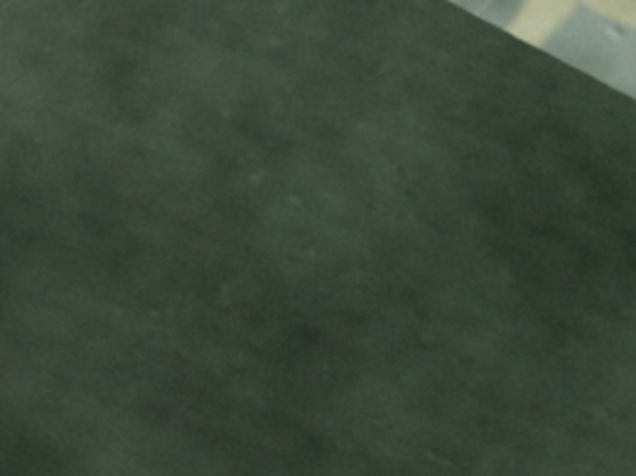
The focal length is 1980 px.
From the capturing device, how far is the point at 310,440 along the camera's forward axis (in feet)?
6.51

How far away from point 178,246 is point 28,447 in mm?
309

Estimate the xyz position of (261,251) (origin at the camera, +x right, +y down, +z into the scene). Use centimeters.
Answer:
(-6.0, 1.4, 212.2)

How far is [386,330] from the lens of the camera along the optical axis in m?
2.10

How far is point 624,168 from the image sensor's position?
7.696ft

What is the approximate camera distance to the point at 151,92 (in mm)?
2230

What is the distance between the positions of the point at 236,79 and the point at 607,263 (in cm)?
46.3

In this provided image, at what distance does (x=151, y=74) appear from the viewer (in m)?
2.25

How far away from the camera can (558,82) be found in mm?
2412

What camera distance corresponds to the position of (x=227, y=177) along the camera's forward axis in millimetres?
2177

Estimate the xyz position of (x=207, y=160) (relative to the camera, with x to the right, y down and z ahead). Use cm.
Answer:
(-12.2, -8.5, 218.5)

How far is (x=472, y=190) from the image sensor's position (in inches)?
88.99

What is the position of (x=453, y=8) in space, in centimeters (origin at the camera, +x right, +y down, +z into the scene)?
(16.5, -28.2, 245.0)

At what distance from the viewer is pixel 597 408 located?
2.10m
